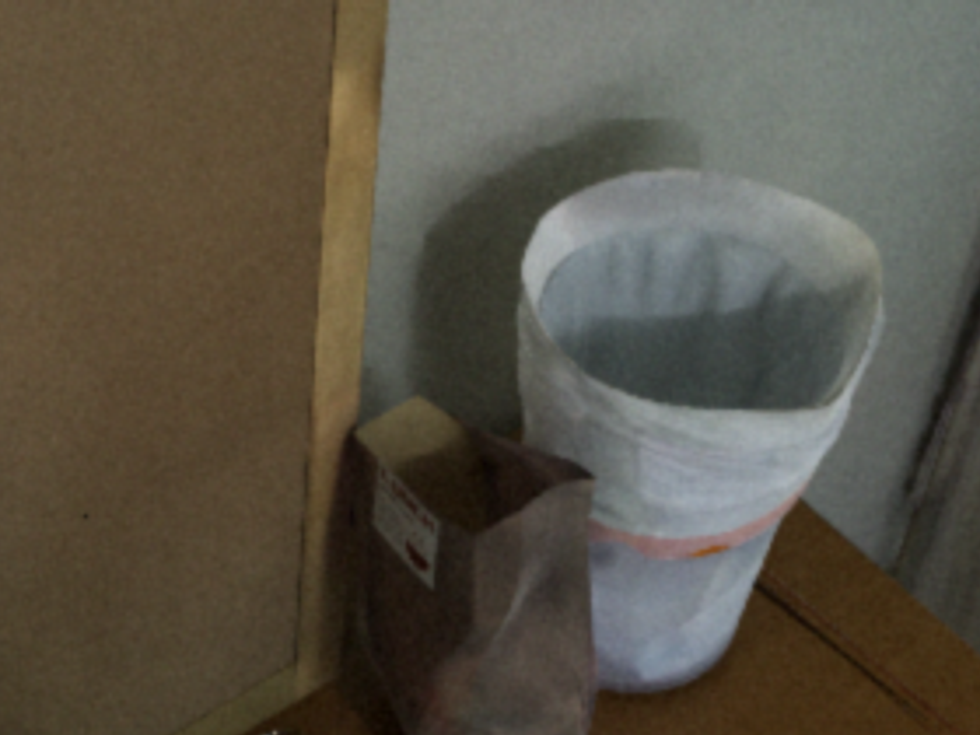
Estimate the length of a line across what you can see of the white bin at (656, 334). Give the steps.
Physical size ≈ 36.5 cm
Edge pixels: (700, 168), (700, 675)
Size in the image = 675 - 168 = 507 px
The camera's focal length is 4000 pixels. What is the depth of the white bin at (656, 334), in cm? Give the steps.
Distance from the camera = focal length * physical size / size in the image = 4000 * 36.5 / 507 = 288.0 cm
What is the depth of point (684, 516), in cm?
269.5
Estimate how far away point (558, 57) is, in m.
2.74
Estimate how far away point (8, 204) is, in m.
2.30
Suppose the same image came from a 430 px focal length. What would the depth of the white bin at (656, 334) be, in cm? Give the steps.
Distance from the camera = focal length * physical size / size in the image = 430 * 36.5 / 507 = 31.0 cm
